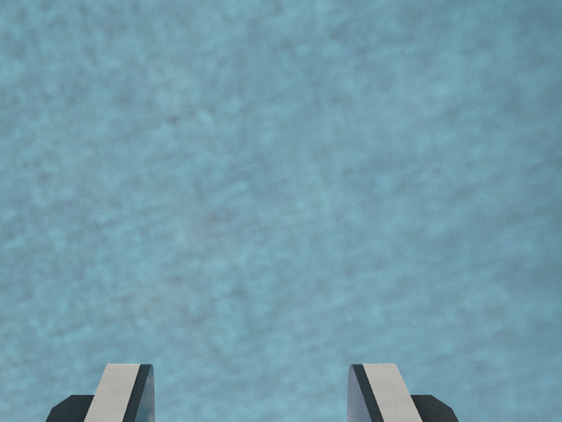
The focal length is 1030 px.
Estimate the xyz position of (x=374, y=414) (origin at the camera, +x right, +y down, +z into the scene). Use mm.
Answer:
(12, 27, 137)

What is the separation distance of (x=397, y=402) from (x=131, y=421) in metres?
0.036

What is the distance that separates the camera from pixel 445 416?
14.7 cm

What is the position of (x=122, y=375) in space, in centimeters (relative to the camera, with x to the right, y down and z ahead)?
(-2.3, 2.4, 14.9)

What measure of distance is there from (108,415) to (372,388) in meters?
0.037

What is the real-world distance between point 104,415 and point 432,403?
0.048m

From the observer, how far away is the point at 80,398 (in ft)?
0.495

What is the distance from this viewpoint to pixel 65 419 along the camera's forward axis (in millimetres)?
144

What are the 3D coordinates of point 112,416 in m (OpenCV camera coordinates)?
(-0.022, 0.027, 0.135)

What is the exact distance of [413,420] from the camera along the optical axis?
136 mm

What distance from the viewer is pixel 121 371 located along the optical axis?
0.494 ft

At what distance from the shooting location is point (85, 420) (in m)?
0.134

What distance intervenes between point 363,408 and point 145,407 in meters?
0.031

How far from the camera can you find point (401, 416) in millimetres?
137

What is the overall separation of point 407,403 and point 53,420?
0.049 metres

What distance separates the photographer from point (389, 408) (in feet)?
0.457

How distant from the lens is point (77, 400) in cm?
15.0
